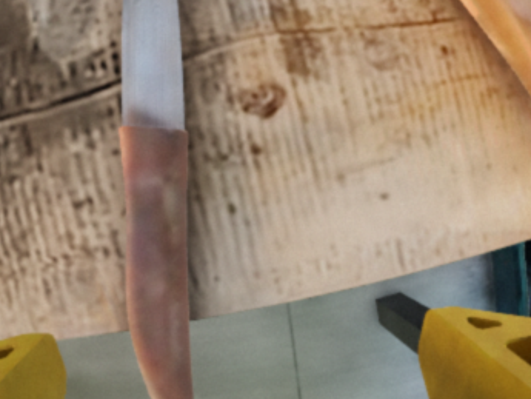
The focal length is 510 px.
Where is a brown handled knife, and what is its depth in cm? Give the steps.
Location: (166, 284)
Opposite edges: (121, 151), (187, 150)
Size in pixels = √((187 - 121)² + (151 - 150)²) = 66 px
True size ≈ 2.0 cm
Depth = focal length · true size / size in pixels = 510 · 2.0 / 66 = 15.5 cm
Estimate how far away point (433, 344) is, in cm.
8.9
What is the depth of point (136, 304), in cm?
15.5
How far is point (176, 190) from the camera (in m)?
0.155
